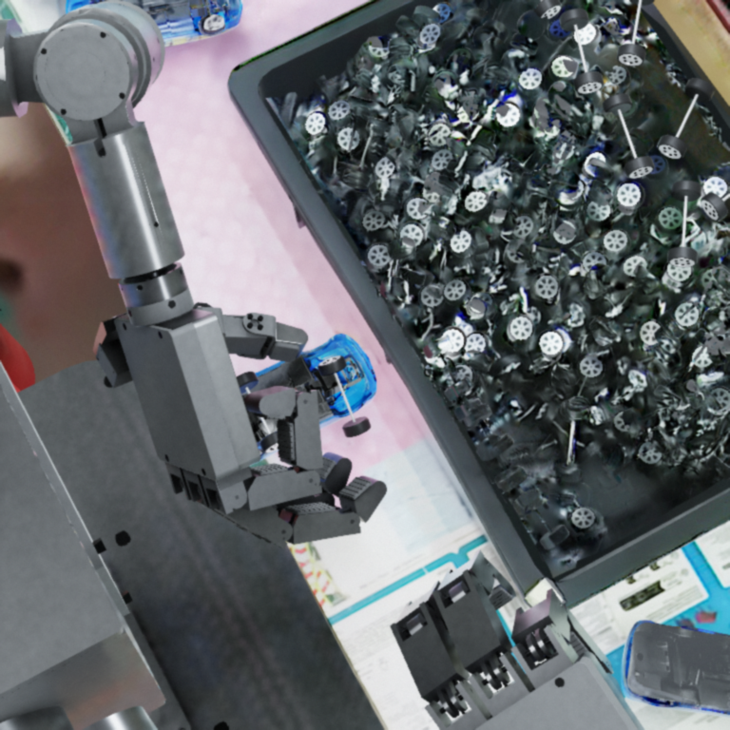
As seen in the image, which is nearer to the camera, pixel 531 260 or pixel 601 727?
pixel 601 727

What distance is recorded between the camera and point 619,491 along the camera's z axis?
138.4 cm

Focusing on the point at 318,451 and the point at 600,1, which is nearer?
the point at 318,451

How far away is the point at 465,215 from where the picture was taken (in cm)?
137.1

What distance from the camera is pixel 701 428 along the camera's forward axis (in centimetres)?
136.9

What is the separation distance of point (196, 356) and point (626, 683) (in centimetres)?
38.8

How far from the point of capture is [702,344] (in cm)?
136.3

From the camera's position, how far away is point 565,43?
1.385m

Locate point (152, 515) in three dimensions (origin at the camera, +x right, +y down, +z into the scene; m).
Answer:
(-0.186, 0.132, 1.716)

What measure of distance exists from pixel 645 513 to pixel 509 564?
140 mm

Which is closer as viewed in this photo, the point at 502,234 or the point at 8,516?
the point at 8,516

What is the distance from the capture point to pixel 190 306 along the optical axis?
124.9 cm

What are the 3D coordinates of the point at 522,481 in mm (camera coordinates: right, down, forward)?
(105, 78, 1314)

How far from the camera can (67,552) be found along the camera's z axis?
31.31 inches

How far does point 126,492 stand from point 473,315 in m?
0.474

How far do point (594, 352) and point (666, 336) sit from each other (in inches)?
2.22

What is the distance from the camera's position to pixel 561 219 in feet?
4.460
